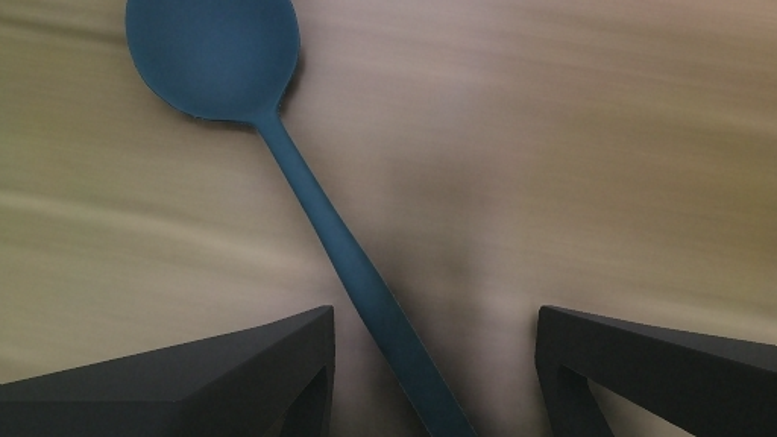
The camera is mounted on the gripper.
For the next grasp on the dark teal spoon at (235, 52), shift left or shift right?
[A] right
[B] left
-> B
How far is it, along the gripper's heading, from the fingertips to the surface at (545, 6)?
[A] 1 inch
[B] 2 inches
-> B
Looking down the gripper's axis, how far ahead of the tips is the surface at (754, 26)?
[A] 1 inch
[B] 3 inches
[C] 2 inches
[D] 4 inches
-> C
How much distance separates the camera from the dark teal spoon?
[A] 5 inches
[B] 3 inches
-> A
How far does the surface at (754, 26) sit to either side of the jaws?
[A] left by 4 inches
[B] right by 4 inches
-> B
